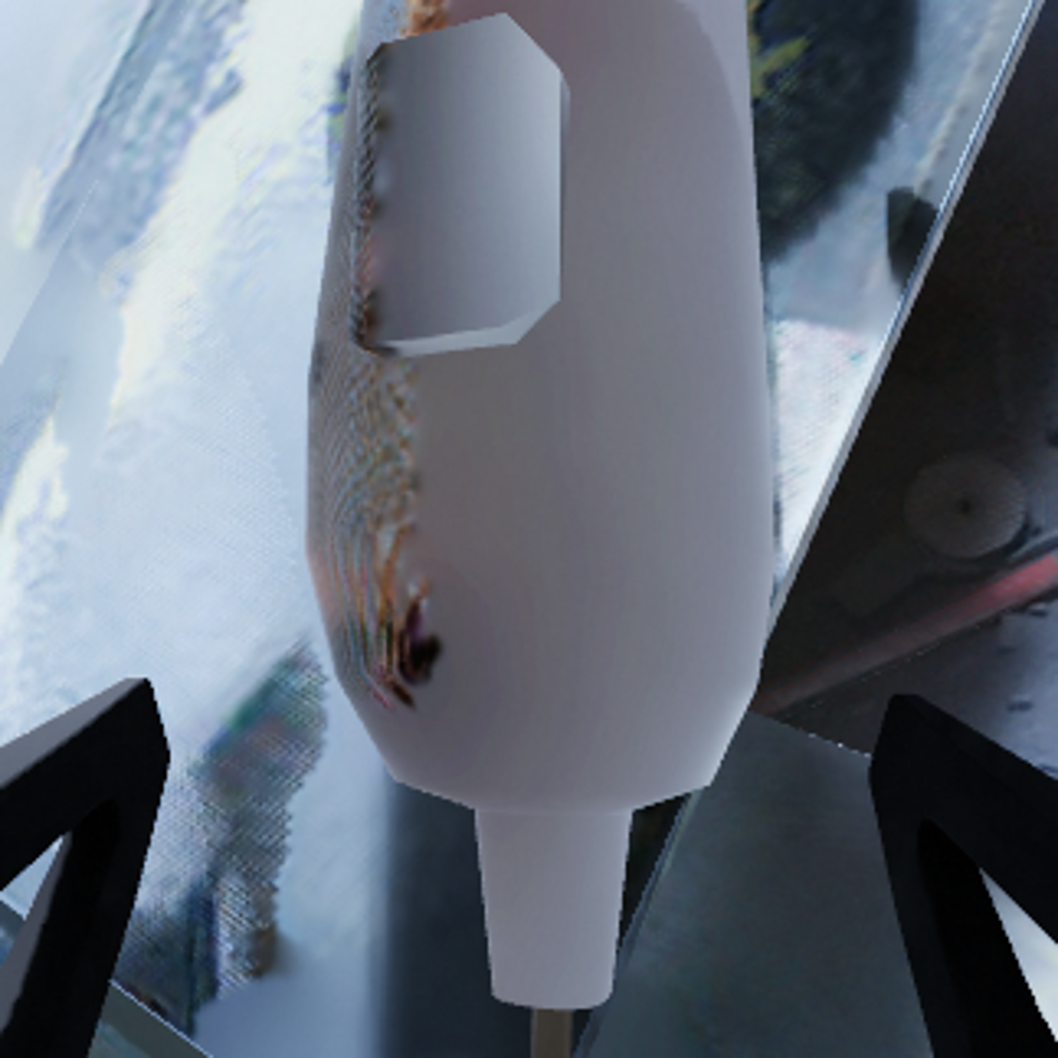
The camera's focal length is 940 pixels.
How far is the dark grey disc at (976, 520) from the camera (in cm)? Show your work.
Real size ≈ 11.2 cm
Edges: (976, 448), (976, 569)
Apparent size = 569 - 448 = 121 px
Depth = focal length * real size / apparent size = 940 * 11.2 / 121 = 87.0 cm
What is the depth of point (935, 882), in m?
0.10
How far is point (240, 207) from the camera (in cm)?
21.7
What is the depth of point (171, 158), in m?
0.23
